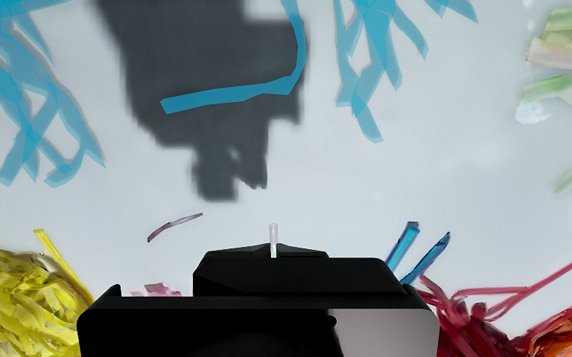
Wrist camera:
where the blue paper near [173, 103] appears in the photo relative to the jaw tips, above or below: above
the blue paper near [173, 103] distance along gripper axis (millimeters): 18
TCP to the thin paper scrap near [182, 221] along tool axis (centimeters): 4.9
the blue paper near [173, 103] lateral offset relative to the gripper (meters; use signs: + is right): -0.065
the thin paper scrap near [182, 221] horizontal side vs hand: left
